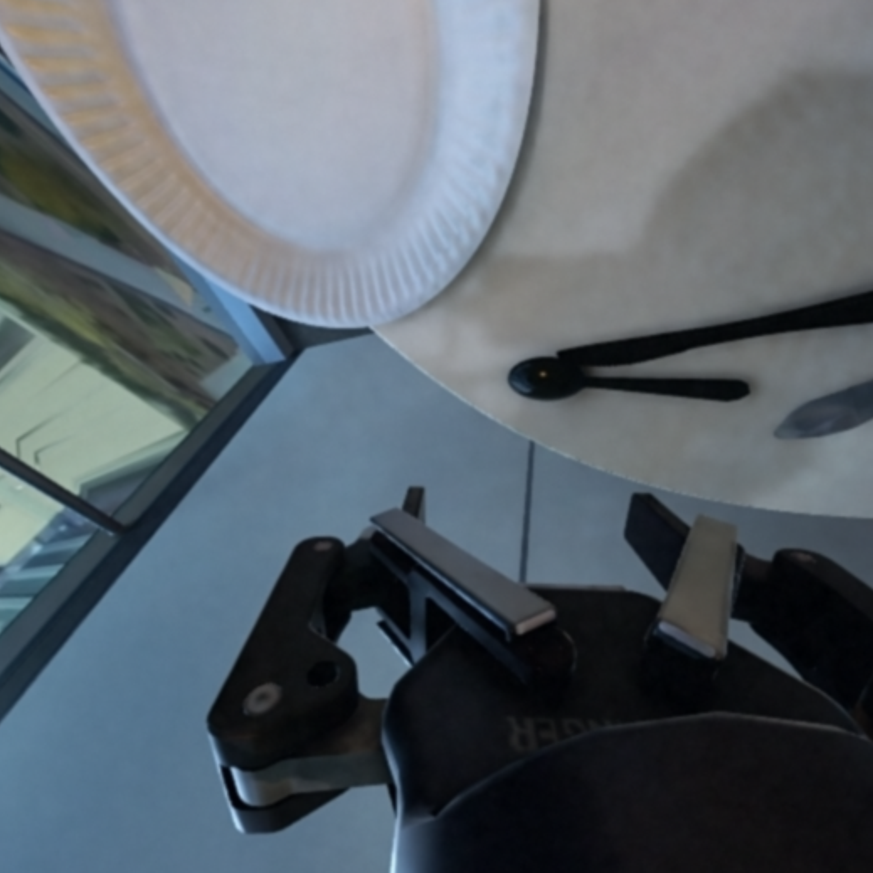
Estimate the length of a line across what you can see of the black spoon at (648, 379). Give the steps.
Actual size: about 14.1 cm
Opposite edges: (507, 379), (738, 379)
Apparent size = 738 - 507 = 231 px
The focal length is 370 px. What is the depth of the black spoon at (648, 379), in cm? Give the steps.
Depth = focal length * actual size / apparent size = 370 * 14.1 / 231 = 22.6 cm
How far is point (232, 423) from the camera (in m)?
1.330
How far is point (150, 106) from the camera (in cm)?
18.5
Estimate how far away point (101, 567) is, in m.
0.969
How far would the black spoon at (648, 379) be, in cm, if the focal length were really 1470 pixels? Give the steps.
Depth = focal length * actual size / apparent size = 1470 * 14.1 / 231 = 89.7 cm
